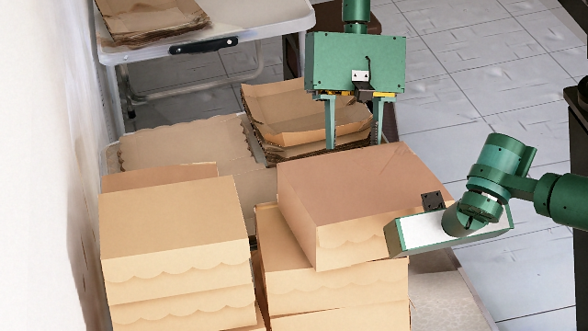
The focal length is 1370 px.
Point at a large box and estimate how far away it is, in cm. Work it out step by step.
Pixel: (189, 250)
Endpoints: (100, 250), (245, 227)
Apparent size = √((245 - 100)² + (250 - 227)²) = 147 px
True size ≈ 20.1 cm
Depth = focal length · true size / apparent size = 1370 · 20.1 / 147 = 187.3 cm
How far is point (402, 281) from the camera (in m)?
1.96
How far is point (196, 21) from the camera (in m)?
3.66
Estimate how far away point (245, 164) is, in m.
2.86
